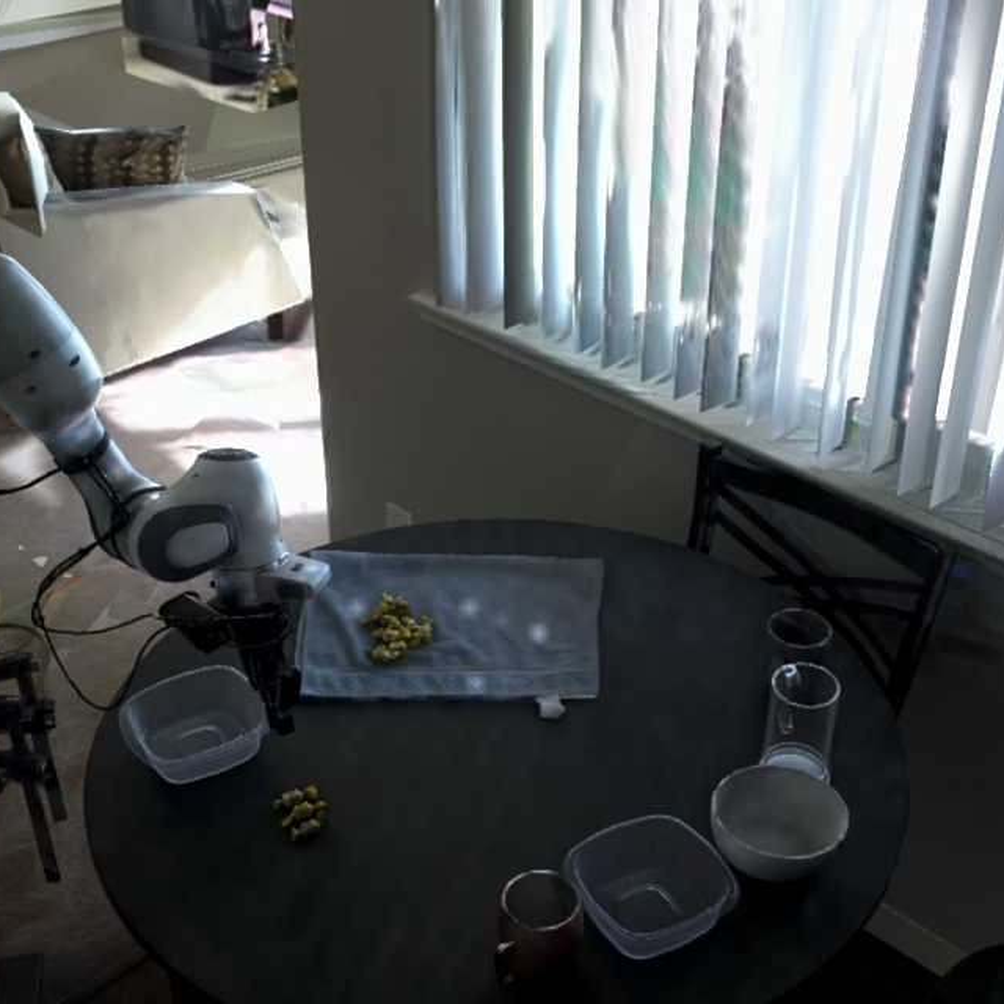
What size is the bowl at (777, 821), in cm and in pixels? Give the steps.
Physical size ~ 16.3 cm
Edge pixels: (711, 823), (848, 823)
Size in the image = 848 - 711 = 137 px
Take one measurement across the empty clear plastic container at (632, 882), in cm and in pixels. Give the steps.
Physical size ~ 16.5 cm
Edge pixels: (619, 823), (687, 942)
Size in the image = sqrt((687 - 619)**2 + (942 - 823)**2) = 137 px
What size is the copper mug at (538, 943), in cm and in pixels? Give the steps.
Physical size ~ 12.0 cm
Edge pixels: (536, 985), (542, 870)
Size in the image = sqrt((542 - 536)**2 + (985 - 870)**2) = 115 px
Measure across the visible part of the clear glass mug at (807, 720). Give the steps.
Physical size ~ 8.4 cm
Edge pixels: (767, 714), (834, 725)
Size in the image = sqrt((834 - 767)**2 + (725 - 714)**2) = 68 px
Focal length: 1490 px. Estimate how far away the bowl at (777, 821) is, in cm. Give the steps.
Depth = focal length * physical size / size in the image = 1490 * 16.3 / 137 = 177.3 cm
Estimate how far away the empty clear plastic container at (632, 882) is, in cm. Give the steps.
Depth = focal length * physical size / size in the image = 1490 * 16.5 / 137 = 179.5 cm
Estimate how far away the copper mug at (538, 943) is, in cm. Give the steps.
Depth = focal length * physical size / size in the image = 1490 * 12.0 / 115 = 155.5 cm
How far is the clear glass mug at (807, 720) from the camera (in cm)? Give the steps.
Depth = focal length * physical size / size in the image = 1490 * 8.4 / 68 = 184.1 cm
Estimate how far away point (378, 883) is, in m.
1.74
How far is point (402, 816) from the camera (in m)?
1.84
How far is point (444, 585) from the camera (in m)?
2.25
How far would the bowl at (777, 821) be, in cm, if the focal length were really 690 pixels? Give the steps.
Depth = focal length * physical size / size in the image = 690 * 16.3 / 137 = 82.1 cm
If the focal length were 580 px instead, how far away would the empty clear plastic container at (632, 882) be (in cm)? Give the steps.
Depth = focal length * physical size / size in the image = 580 * 16.5 / 137 = 69.9 cm
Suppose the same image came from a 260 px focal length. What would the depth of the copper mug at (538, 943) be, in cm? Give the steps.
Depth = focal length * physical size / size in the image = 260 * 12.0 / 115 = 27.1 cm
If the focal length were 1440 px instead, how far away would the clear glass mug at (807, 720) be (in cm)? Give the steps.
Depth = focal length * physical size / size in the image = 1440 * 8.4 / 68 = 177.9 cm
